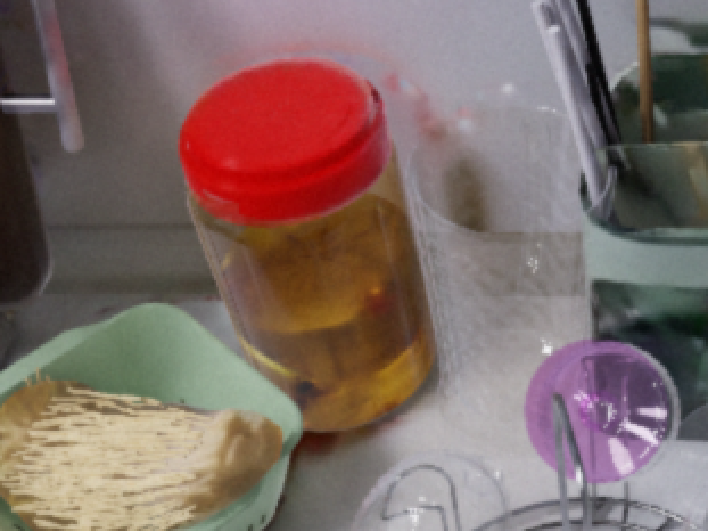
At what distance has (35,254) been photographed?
2.098 feet

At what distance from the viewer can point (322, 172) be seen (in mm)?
563

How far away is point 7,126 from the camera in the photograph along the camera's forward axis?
61.2cm

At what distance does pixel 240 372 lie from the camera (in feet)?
2.03

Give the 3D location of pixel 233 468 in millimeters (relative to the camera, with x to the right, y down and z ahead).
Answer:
(-46, 80, 554)

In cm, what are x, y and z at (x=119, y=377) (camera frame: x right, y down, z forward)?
(-10.5, 5.2, 66.0)

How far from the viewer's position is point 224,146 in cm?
57.5

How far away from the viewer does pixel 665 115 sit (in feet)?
1.90

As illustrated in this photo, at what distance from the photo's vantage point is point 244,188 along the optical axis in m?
0.56

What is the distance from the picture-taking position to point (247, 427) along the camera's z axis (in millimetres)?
561

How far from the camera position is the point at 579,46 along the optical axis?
1.737 feet

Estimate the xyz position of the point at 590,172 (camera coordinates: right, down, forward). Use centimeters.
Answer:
(9.2, -3.6, 53.5)
